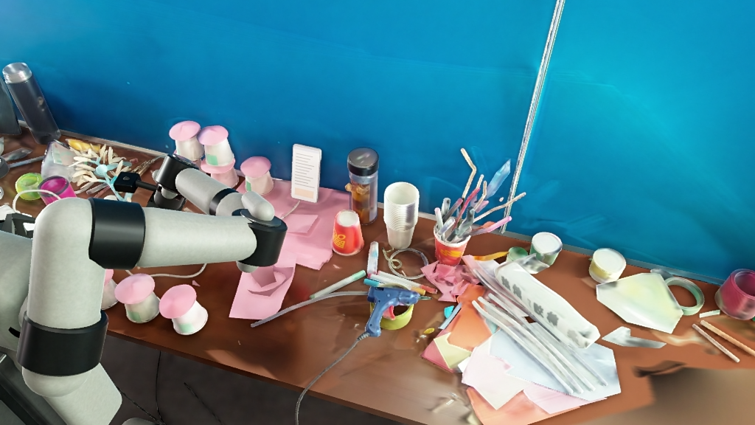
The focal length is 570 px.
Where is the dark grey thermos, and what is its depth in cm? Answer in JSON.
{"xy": [36, 108], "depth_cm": 149.1}
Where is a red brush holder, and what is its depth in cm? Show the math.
Pixel: (442, 242)
Opposite edges: (435, 248), (510, 167)
Size in the image = sqrt((510 - 435)^2 + (248 - 167)^2) = 110 px
Real size: about 23.5 cm
Distance from the camera = focal length * real size / size in the image = 570 * 23.5 / 110 = 121.8 cm
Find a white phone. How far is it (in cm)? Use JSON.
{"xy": [304, 189], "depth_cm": 141.8}
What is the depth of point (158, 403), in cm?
184.0
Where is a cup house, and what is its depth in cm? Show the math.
Pixel: (217, 136)
Opposite edges: (209, 126), (220, 165)
Size in the image = sqrt((220 - 209)^2 + (165 - 126)^2) = 41 px
Real size: about 9.7 cm
Distance from the camera = focal length * real size / size in the image = 570 * 9.7 / 41 = 134.9 cm
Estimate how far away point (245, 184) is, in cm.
145.0
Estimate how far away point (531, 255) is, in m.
1.243
